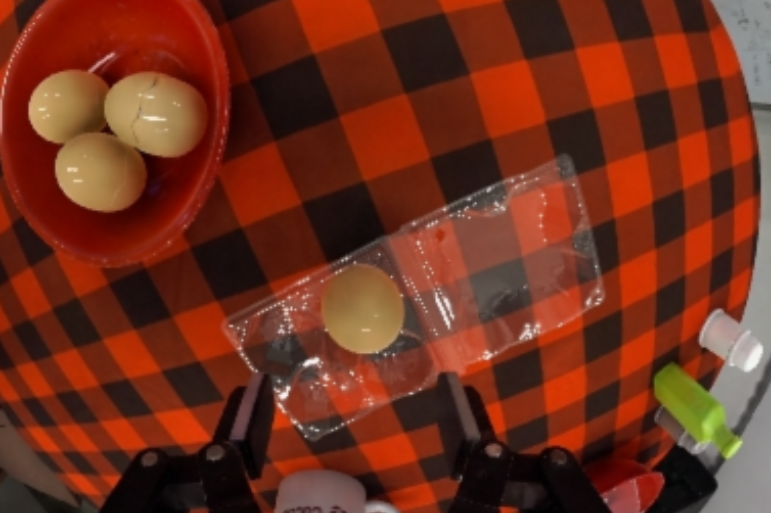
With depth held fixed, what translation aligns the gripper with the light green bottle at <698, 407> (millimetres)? 303 to the right, 109 down
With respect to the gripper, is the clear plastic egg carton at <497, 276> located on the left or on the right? right
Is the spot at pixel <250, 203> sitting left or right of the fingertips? left
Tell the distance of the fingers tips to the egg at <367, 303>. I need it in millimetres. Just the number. 43
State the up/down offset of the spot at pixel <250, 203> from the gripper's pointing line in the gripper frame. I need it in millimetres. 50 up
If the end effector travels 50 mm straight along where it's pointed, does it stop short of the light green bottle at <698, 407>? No
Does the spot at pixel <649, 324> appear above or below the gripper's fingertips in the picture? Above
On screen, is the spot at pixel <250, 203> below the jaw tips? No
